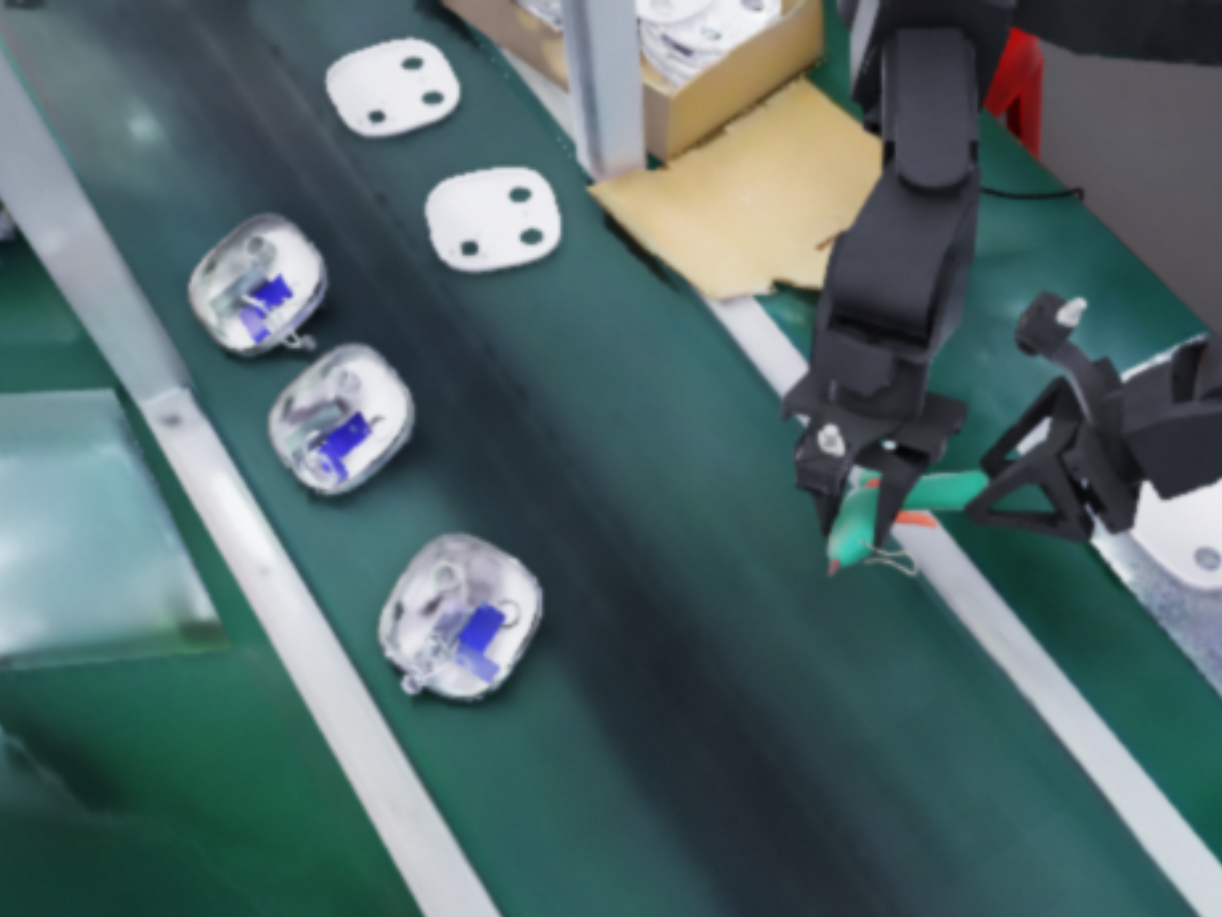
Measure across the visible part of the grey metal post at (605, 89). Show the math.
Physical size ≈ 5.9 cm
Edge pixels: (571, 92), (642, 87)
Size in pixels = √((642 − 571)² + (92 − 87)²) = 71 px
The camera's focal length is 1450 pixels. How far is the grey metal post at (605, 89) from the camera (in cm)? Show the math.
Depth = focal length × physical size / size in pixels = 1450 × 5.9 / 71 = 120.5 cm
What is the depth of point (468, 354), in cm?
119.7
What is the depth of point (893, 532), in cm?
110.4
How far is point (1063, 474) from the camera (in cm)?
84.6
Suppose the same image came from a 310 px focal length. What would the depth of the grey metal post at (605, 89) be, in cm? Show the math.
Depth = focal length × physical size / size in pixels = 310 × 5.9 / 71 = 25.8 cm
